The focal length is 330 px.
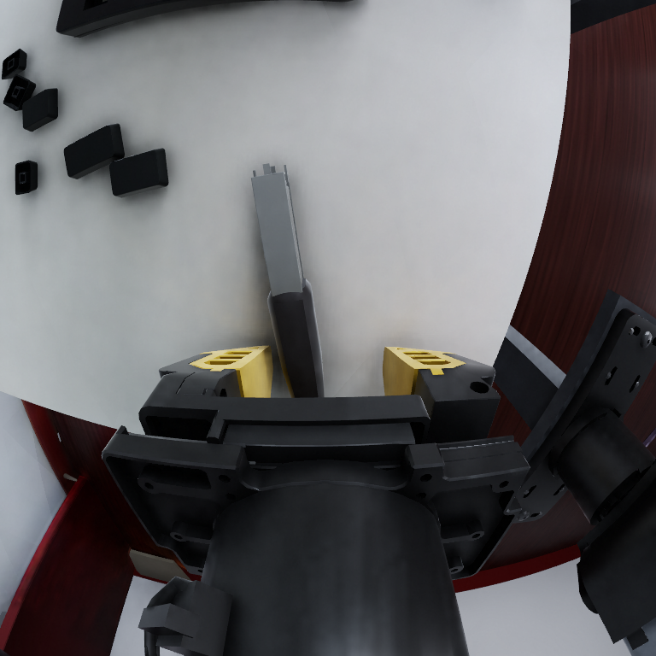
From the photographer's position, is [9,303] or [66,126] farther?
[9,303]

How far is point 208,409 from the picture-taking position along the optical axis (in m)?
0.07

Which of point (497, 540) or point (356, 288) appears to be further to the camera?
point (356, 288)

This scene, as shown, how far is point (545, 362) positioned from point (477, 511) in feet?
0.81

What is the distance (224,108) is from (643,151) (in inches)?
58.45

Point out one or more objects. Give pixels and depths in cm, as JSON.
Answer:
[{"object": "dark handled utensil", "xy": [277, 207], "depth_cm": 11.3}, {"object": "removed black keycap", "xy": [97, 149], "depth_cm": 10.9}]

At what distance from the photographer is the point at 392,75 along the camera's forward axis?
111 mm

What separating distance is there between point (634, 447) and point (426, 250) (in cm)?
18.4

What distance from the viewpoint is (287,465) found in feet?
0.21

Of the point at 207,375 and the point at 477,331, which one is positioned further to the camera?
the point at 477,331

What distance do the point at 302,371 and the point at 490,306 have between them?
0.10 meters

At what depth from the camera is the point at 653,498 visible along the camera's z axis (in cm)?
9.4

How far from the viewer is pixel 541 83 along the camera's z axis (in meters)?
0.11

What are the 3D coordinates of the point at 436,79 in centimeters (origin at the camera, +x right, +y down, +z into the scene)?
(4.7, -10.7, 11.1)

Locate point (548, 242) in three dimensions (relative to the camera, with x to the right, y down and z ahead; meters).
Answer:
(0.700, -0.272, 0.875)

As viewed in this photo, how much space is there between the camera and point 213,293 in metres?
0.15

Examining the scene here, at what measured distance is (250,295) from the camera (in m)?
0.15

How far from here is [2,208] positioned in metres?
0.12
